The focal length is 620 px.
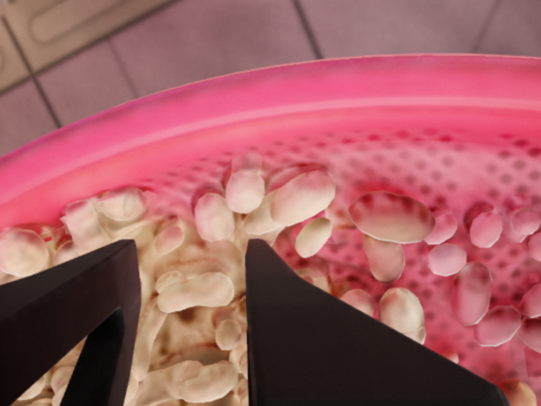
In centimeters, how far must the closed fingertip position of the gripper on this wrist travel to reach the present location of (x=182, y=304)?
8.8

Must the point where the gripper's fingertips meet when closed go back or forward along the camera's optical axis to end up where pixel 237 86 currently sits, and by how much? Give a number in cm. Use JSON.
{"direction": "forward", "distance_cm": 2.6}

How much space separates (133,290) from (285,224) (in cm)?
9.0

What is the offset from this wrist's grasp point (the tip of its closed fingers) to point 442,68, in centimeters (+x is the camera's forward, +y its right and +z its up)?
(1.6, 5.3, 4.3)

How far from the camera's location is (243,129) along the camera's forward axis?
6.45 inches

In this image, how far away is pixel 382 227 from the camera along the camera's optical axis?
0.641 feet

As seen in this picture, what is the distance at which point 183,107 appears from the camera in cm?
15.2

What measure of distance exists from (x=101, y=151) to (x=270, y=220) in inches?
2.67

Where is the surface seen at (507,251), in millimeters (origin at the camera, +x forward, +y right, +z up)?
(207, 79, -16)

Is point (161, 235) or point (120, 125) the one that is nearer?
point (120, 125)

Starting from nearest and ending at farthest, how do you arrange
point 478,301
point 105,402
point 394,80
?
point 105,402 → point 394,80 → point 478,301

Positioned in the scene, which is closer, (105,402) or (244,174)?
(105,402)

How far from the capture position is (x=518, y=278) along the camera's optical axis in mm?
209

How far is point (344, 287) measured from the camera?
0.22 m

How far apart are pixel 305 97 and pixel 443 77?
0.03 meters

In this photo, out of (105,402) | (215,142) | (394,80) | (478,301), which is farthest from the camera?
(478,301)

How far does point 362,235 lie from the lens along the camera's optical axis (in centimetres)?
21.6

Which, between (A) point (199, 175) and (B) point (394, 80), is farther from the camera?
(A) point (199, 175)

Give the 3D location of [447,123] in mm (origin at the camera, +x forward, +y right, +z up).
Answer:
(177, 50, 22)

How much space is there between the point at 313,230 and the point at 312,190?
1.6cm

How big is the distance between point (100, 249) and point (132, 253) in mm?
11

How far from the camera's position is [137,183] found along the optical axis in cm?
20.8

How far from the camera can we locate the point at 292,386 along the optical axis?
47 mm

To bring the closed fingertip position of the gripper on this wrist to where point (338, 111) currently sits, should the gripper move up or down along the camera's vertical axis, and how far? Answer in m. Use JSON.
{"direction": "up", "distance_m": 0.034}

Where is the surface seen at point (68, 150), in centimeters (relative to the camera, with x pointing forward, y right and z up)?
(16.1, -5.2, 1.3)

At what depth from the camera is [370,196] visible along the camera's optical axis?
197 mm

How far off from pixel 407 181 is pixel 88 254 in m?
0.13
